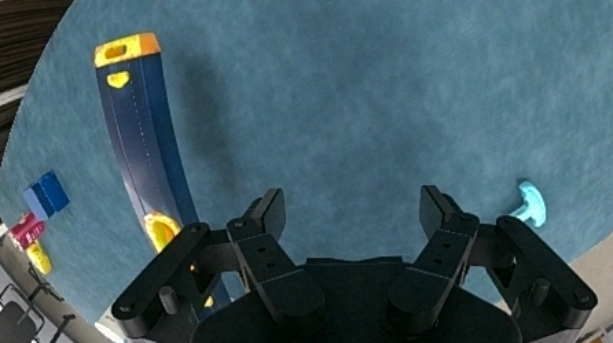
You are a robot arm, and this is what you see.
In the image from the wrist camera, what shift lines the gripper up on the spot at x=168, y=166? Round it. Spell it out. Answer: left by thirteen centimetres and up by one centimetre
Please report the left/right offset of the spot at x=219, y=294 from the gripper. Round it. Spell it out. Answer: left by twelve centimetres
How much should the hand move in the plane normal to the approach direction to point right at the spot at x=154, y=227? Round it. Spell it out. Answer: left by sixteen centimetres and down by four centimetres
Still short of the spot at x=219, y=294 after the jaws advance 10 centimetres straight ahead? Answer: no
